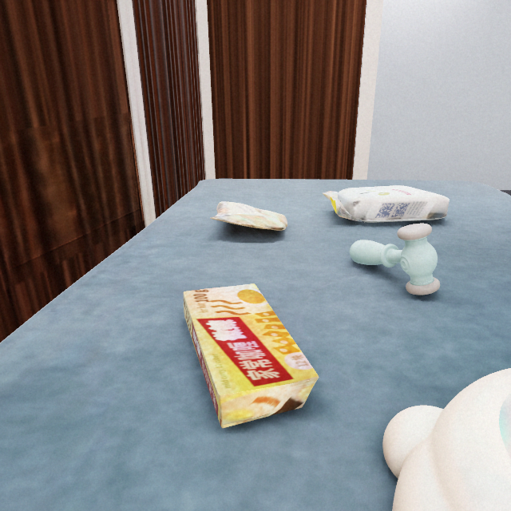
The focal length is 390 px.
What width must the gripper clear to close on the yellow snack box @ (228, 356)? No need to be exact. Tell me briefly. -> roughly 7 cm
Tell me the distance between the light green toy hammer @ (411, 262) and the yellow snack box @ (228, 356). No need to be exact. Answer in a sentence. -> My estimate is 22 cm.
